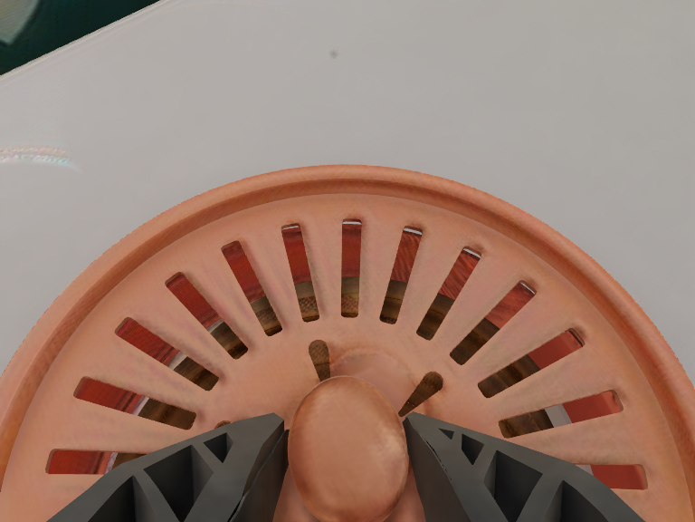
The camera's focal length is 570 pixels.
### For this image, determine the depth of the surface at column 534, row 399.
about 0.134 meters

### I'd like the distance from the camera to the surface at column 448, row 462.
about 0.089 meters

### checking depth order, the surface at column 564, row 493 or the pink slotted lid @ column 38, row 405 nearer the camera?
the surface at column 564, row 493

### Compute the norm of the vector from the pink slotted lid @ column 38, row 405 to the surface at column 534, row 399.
about 0.115 meters

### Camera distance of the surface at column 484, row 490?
about 0.079 meters

